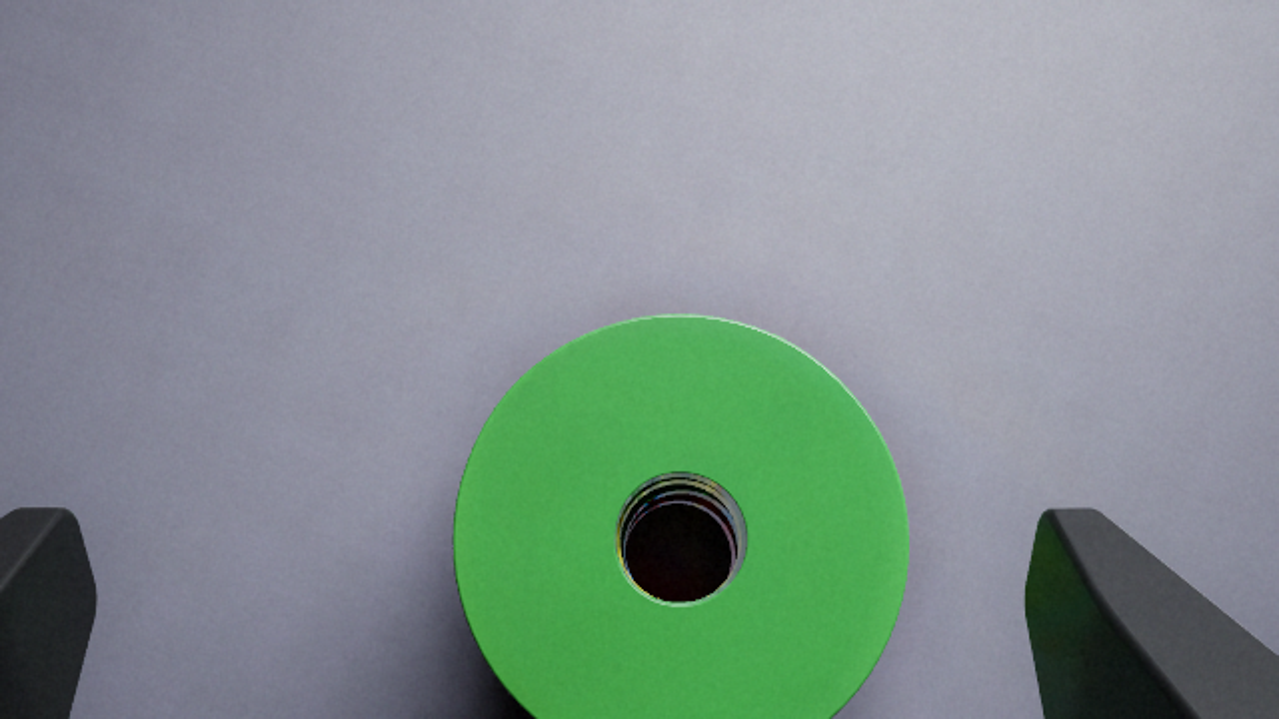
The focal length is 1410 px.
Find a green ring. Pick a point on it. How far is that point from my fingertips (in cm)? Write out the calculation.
Where the fingertips would meet: at (559, 559), depth: about 11.2 cm
Green ring: at (664, 376), depth: about 13.9 cm
Forward = object depth - fingertip depth = 13.9 - 11.2 = 2.7 cm
Right of the fingertips: about 0.9 cm
Down from the fingertips: about -1.4 cm
Straight-line distance = sqrt(forward^2 + right^2 + down^2) = sqrt(2.7^2 + 0.9^2 + (-1.4)^2) = 3.2 cm
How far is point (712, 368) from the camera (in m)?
0.139
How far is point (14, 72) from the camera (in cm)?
17.9
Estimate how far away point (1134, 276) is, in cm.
17.4
